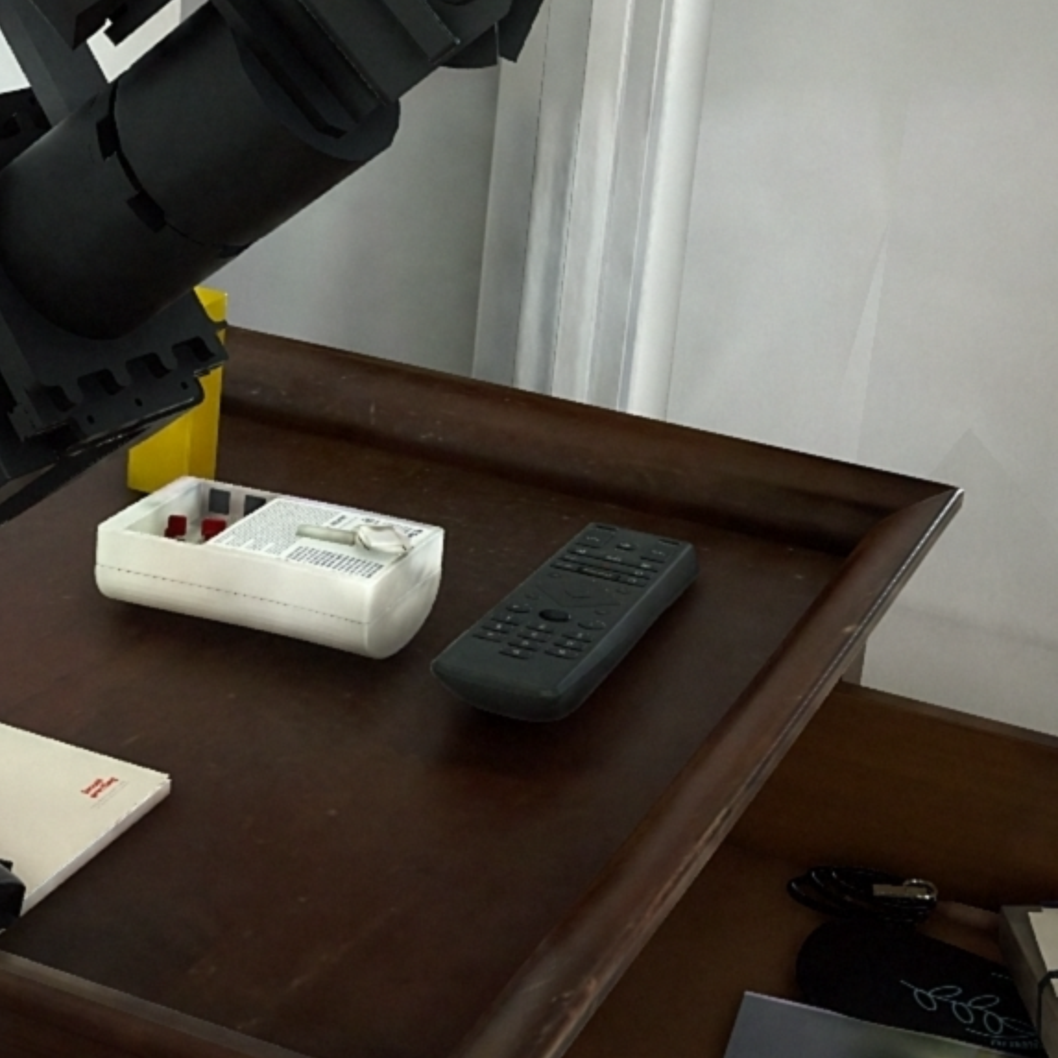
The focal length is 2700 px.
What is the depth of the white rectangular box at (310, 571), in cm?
96.5
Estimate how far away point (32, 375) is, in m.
0.713
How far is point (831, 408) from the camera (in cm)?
222.1
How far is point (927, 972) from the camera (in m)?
0.988
